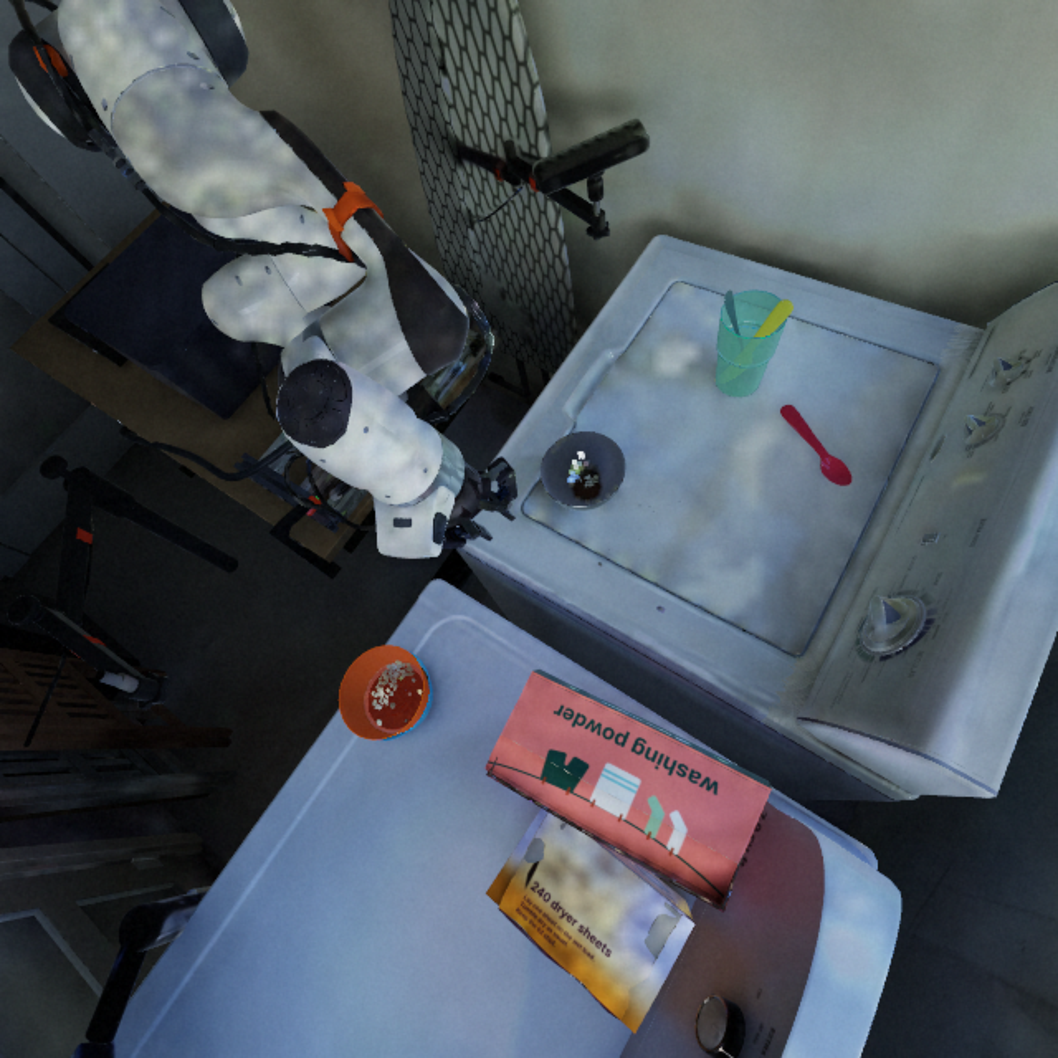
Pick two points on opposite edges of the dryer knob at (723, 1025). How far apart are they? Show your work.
True span ≈ 4.8 cm
Edge pixels: (694, 1025), (745, 1025)
Span in pixels = 745 - 694 = 51 px
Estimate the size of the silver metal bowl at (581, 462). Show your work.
True span ≈ 12.1 cm
Edge pixels: (540, 471), (624, 471)
Span in pixels = 624 - 540 = 84 px
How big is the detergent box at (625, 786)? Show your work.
True span ≈ 22.3 cm
Edge pixels: (504, 726), (747, 847)
Span in pixels = √((747 - 504)² + (847 - 726)²) = 271 px
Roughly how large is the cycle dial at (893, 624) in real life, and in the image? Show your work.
True span ≈ 5.8 cm
Edge pixels: (864, 622), (917, 626)
Span in pixels = √((917 - 864)² + (626 - 622)²) = 53 px
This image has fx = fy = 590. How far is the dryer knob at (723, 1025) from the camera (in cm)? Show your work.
Distance = focal length × true span / span in pixels = 590 × 4.8 / 51 = 55.5 cm
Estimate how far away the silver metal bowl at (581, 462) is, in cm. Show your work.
Distance = focal length × true span / span in pixels = 590 × 12.1 / 84 = 85.0 cm
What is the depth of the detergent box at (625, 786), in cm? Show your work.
Distance = focal length × true span / span in pixels = 590 × 22.3 / 271 = 48.5 cm
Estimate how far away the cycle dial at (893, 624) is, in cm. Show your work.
Distance = focal length × true span / span in pixels = 590 × 5.8 / 53 = 64.6 cm
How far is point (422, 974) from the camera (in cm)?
68.1
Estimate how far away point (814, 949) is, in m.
0.509
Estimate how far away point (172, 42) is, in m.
0.489
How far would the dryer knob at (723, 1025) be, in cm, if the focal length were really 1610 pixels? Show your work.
Distance = focal length × true span / span in pixels = 1610 × 4.8 / 51 = 151.5 cm
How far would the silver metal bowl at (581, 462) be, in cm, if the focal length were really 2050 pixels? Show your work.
Distance = focal length × true span / span in pixels = 2050 × 12.1 / 84 = 295.3 cm
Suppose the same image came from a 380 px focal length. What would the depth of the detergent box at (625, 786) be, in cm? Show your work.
Distance = focal length × true span / span in pixels = 380 × 22.3 / 271 = 31.3 cm
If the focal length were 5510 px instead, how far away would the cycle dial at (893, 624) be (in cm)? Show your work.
Distance = focal length × true span / span in pixels = 5510 × 5.8 / 53 = 603.0 cm
